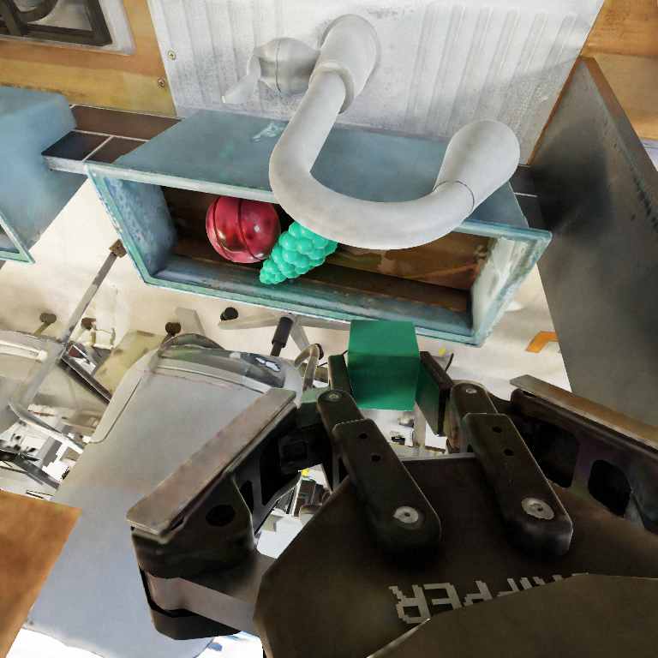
[request] What's the z-distance of the spot at pixel (414, 560) from the camera?
A) 6.7 cm B) 10.0 cm
[reply] A
[request] What's the depth to the chair at (57, 377)?
A) 128.0 cm B) 60.3 cm C) 28.4 cm D) 13.4 cm
[reply] A
[request] The spot at pixel (239, 410) — depth?
A) 183.7 cm B) 86.1 cm
[reply] B
[request] Report the depth value at the grey faucet spout at (354, 220).
A) 22.2 cm B) 14.9 cm
[reply] B
[request] Length of the straight line joining the chair at (57, 377) and the green block at (388, 361)?
A) 148.7 cm B) 289.0 cm C) 76.6 cm D) 39.4 cm
[reply] A
[request] Of the spot at pixel (145, 83) and the spot at pixel (287, 211), which has the smaller depth?
A) the spot at pixel (145, 83) B) the spot at pixel (287, 211)
[reply] B
